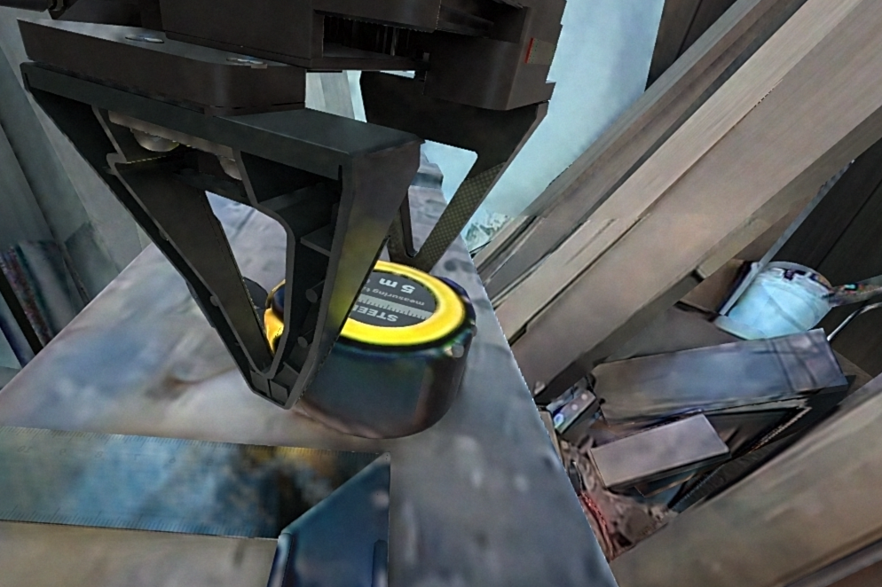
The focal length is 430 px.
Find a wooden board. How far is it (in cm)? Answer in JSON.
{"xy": [828, 97], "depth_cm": 65.7}
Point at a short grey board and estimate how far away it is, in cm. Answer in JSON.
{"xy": [741, 362], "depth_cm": 83.0}
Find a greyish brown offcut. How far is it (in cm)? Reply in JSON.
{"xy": [622, 473], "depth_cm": 86.4}
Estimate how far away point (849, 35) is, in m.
0.667
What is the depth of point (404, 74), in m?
0.157
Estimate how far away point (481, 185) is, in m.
0.153
